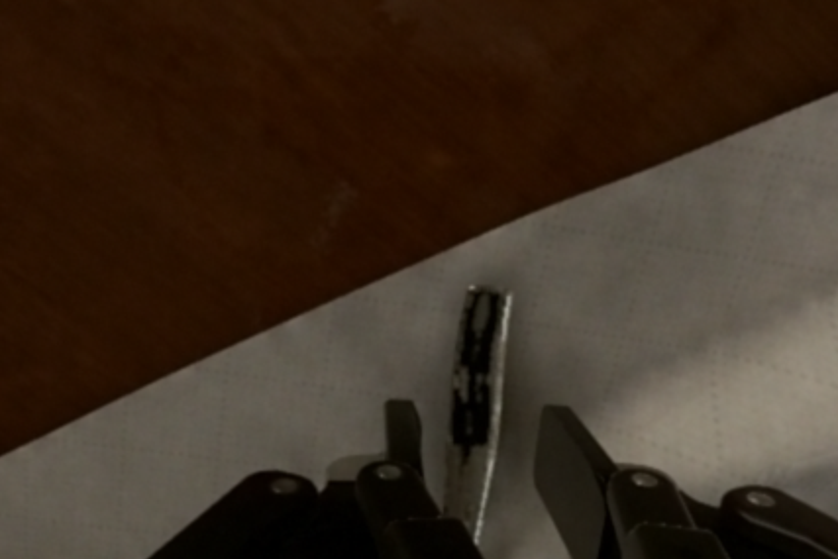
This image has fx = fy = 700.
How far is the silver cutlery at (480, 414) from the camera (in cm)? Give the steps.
Real span: about 1.4 cm
Opposite edges: (447, 411), (500, 417)
Span in the image = sqrt((500 - 447)^2 + (417 - 411)^2) = 53 px
Distance from the camera = focal length * real span / span in the image = 700 * 1.4 / 53 = 18.5 cm
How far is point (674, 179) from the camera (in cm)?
17.7
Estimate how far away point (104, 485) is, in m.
0.20
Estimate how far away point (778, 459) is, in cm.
17.7
